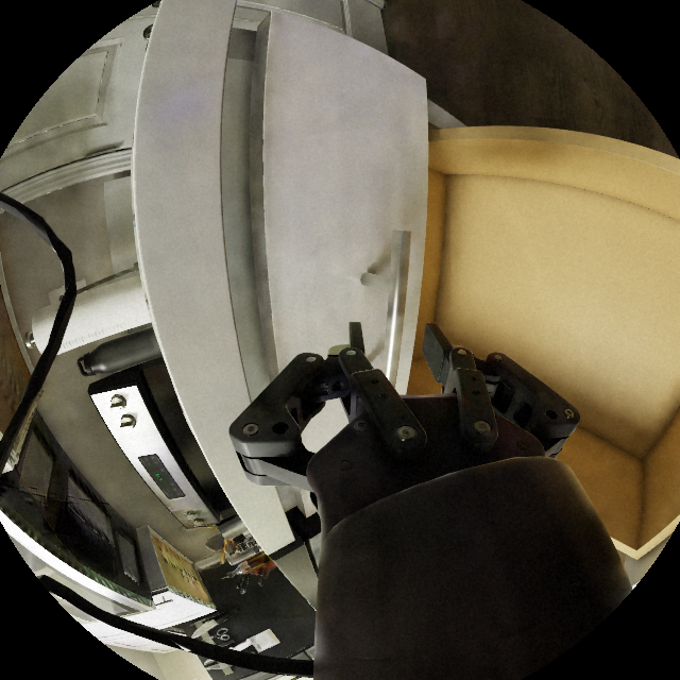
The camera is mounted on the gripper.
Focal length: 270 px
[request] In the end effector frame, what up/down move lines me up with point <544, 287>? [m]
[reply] Up 0.003 meters.
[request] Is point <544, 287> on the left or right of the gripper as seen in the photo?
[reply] Right.
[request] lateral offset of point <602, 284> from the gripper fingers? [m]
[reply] Right 0.327 meters.
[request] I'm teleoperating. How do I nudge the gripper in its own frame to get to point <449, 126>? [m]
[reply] Right 0.093 meters, then up 0.196 meters, then forward 0.162 meters.
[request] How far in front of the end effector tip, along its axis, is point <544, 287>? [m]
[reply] 0.162 meters.
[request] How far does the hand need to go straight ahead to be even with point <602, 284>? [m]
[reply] 0.093 meters.
